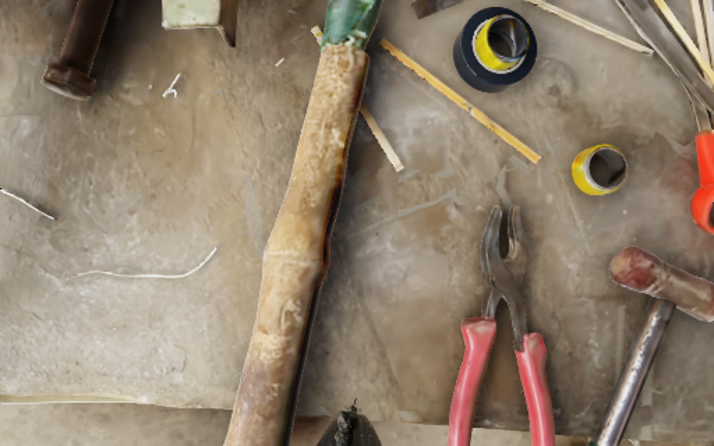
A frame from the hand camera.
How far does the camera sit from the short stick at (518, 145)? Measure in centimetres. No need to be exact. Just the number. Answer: 34
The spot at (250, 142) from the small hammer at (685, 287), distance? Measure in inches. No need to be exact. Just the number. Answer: 13
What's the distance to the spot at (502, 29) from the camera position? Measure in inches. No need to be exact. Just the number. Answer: 13
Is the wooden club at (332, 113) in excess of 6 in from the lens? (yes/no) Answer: Yes
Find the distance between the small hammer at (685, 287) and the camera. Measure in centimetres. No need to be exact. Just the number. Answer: 33
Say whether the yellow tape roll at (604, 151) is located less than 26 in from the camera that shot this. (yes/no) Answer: Yes
